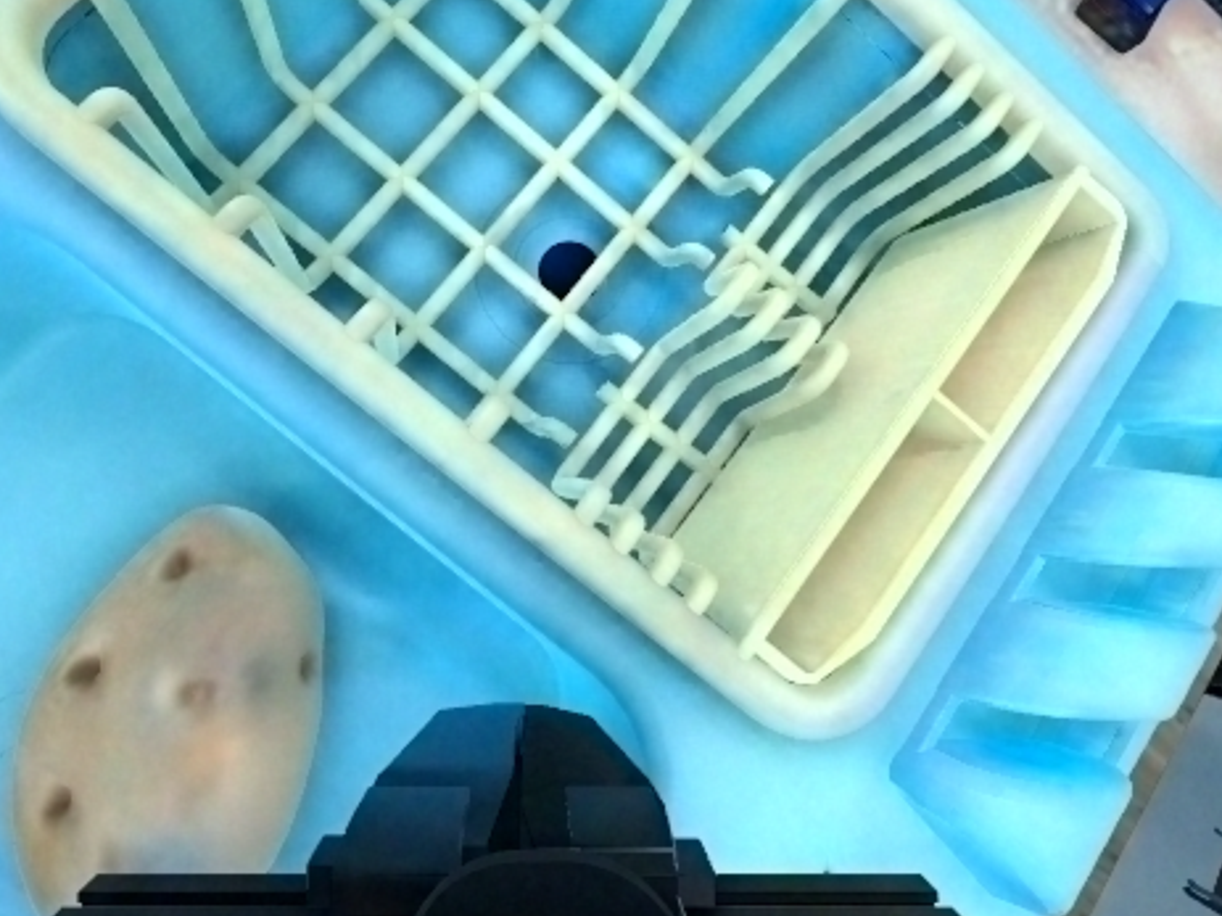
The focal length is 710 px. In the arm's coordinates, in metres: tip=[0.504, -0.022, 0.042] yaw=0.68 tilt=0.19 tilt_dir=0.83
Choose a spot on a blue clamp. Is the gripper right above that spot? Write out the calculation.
Blue clamp: pixel (1117, 22)
Spot straight below the gripper: (489, 691)
Offset right in the picture ~ 0.220 m
Offset up in the picture ~ 0.208 m
Picture right, in the arm's axes = (cos(yaw), sin(yaw)) = (cos(0.68), sin(0.68)) = (0.778, 0.629)
Picture up, in the arm's axes = (-sin(yaw), cos(yaw)) = (-0.629, 0.778)
Move = offset right * picture right + offset up * picture up = 0.220 * (0.778, 0.629) + 0.208 * (-0.629, 0.778) = (0.040, 0.300) m
Target = tip + move = (0.504, -0.022) + (0.040, 0.300) = (0.544, 0.278) m
Length of the move = sqrt(0.040**2 + 0.300**2) = 0.303 m
Lined up (within 0.02 m)? 0.303 >= 0.02, so no
